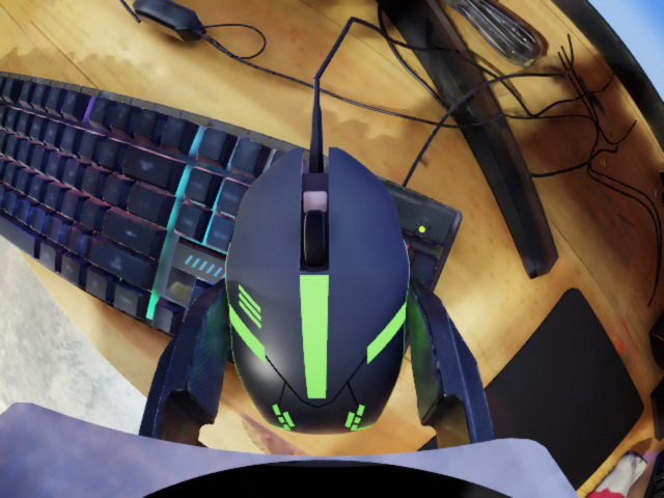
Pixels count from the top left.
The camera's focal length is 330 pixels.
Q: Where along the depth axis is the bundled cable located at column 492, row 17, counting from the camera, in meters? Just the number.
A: 0.163
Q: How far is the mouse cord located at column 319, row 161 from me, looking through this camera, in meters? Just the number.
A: 0.119
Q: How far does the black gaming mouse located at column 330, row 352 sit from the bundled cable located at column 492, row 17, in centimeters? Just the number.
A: 21.9
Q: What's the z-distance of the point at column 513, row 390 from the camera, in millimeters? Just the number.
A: 200
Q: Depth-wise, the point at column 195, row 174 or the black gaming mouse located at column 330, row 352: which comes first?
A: black gaming mouse located at column 330, row 352
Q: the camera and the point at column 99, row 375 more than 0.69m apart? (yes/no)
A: yes
